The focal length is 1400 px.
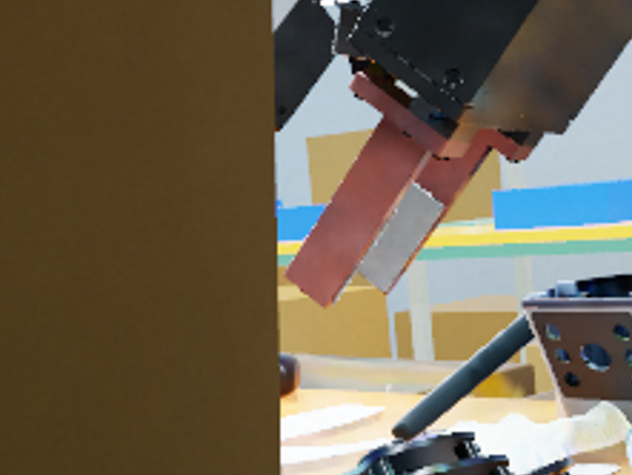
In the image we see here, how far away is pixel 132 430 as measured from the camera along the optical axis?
136 millimetres

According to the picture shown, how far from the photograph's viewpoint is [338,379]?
2.029 m

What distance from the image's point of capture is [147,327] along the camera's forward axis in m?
0.136

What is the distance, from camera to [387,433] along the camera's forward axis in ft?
2.068

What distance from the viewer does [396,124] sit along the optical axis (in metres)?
0.442

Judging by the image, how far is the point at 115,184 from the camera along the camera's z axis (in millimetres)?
132

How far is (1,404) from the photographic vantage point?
125 millimetres

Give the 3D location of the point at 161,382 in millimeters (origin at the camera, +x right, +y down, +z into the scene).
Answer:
(-15, 14, 138)

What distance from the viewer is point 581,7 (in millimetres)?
448

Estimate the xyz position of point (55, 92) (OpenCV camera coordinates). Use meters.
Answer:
(-0.023, -0.013, 0.127)

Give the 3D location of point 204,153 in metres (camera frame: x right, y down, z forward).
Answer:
(-0.011, -0.008, 0.140)

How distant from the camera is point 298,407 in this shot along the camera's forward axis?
734 millimetres
